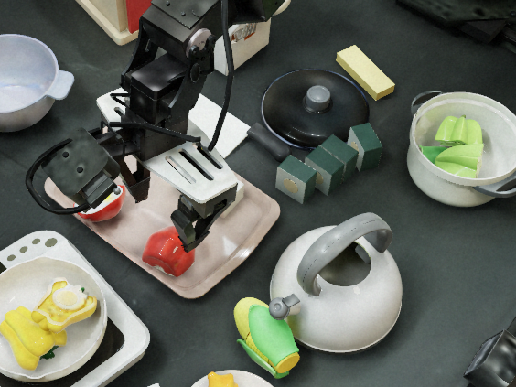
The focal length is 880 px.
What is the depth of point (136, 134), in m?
0.71
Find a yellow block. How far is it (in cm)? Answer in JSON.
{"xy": [362, 68], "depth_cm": 101.7}
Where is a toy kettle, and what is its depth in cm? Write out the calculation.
Pixel: (321, 305)
Edges: (322, 226), (346, 354)
Size in the image = √((346 - 322)² + (354 - 226)²) = 130 px
True size ≈ 12.0 cm
Distance = focal length · true size / size in the image = 880 · 12.0 / 130 = 81.2 cm
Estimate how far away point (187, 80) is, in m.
0.67
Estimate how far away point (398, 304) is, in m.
0.81
